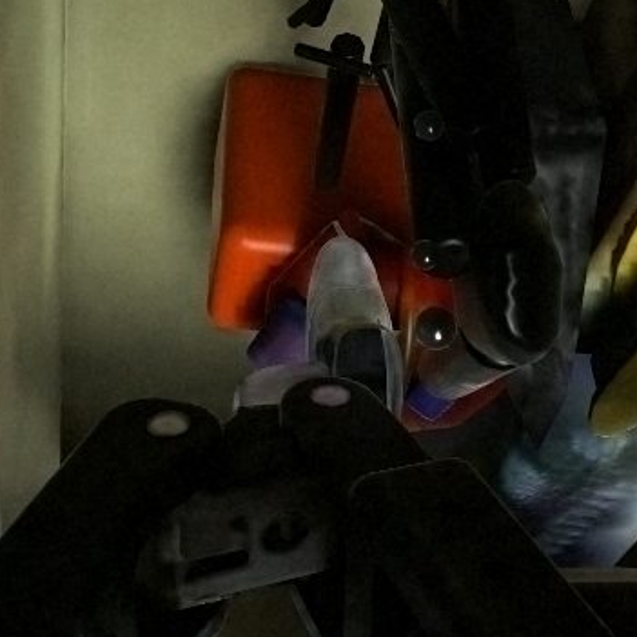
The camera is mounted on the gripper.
Operator: Ranking the black jointed rod at x=505, y=262 and point x=89, y=224 by distance from the camera, which comes out farther?
A. point x=89, y=224
B. the black jointed rod at x=505, y=262
Robot: A
Operator: Depth-wise, which is further back, point x=527, y=11 or point x=142, y=556?
A. point x=527, y=11
B. point x=142, y=556
Robot: A
Operator: How far is point x=474, y=64 beyond point x=137, y=525 as seen from the camera?
A. 194 mm
B. 89 mm
C. 424 mm
Robot: B
Operator: Could you estimate how far point x=75, y=617 is from the camera?
A. 88 mm
B. 47 mm
Robot: A
Operator: Can you estimate how far point x=527, y=11 is from the black jointed rod at x=505, y=262?
A. 1171 mm
B. 251 mm
C. 542 mm
D. 2529 mm
Robot: B
